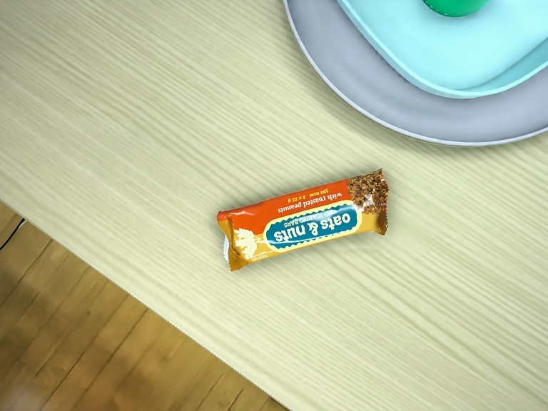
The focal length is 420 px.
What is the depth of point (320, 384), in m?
0.289
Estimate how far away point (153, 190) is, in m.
0.306
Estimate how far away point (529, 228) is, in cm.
29.9
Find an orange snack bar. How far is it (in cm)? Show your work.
Location: (303, 216)
Endpoints: (224, 244), (387, 200)
Size in the image = sqrt((387 - 224)^2 + (244 - 200)^2) = 169 px
Real size ≈ 11.5 cm
Depth = focal length * real size / size in the image = 420 * 11.5 / 169 = 28.6 cm
